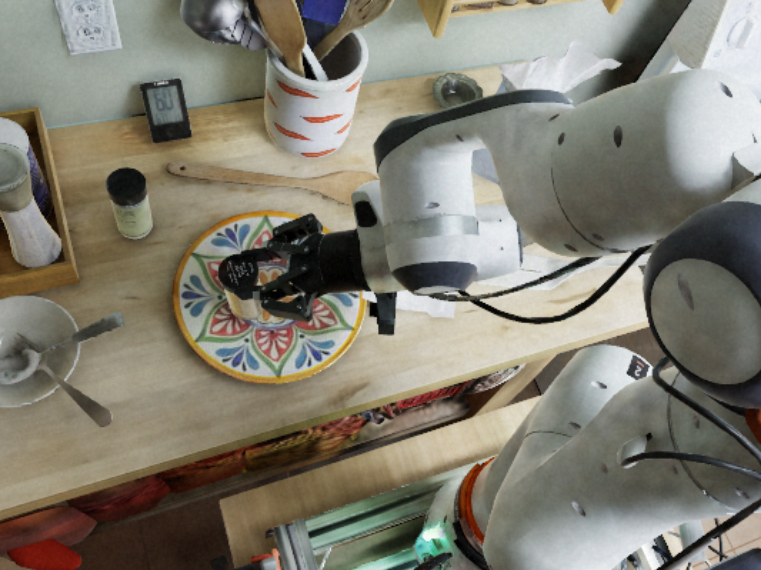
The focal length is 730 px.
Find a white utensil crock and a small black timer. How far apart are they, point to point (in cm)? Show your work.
White utensil crock: pixel (321, 110), depth ≈ 104.4 cm
Small black timer: pixel (169, 123), depth ≈ 108.9 cm
Offset in the image plane ≈ 23.4 cm
Depth offset = 108.9 - 104.4 = 4.5 cm
Total distance = sqrt(offset in the image plane^2 + depth offset^2) = sqrt(23.4^2 + 4.5^2) = 23.8 cm
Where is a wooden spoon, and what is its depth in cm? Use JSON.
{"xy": [330, 185], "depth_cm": 112.8}
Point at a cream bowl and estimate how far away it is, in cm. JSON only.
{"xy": [42, 316], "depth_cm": 92.4}
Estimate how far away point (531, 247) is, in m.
1.16
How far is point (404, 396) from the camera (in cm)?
103.5
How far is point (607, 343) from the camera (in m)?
1.69
